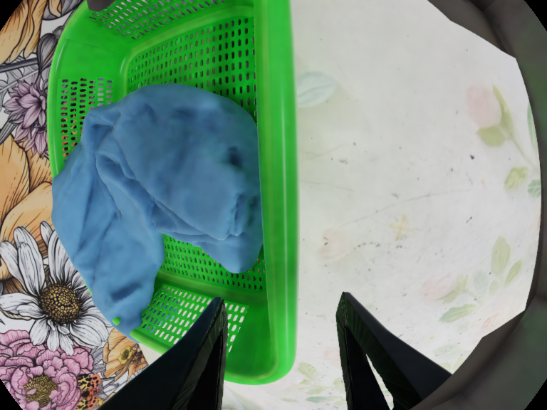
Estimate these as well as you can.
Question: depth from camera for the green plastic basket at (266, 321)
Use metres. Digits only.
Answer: 0.20

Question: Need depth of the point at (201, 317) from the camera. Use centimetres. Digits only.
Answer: 8

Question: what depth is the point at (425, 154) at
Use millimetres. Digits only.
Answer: 154

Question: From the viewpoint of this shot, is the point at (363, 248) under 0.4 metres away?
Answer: Yes.

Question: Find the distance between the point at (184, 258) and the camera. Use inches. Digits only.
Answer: 10

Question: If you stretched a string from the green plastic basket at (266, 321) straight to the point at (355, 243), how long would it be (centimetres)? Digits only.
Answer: 12

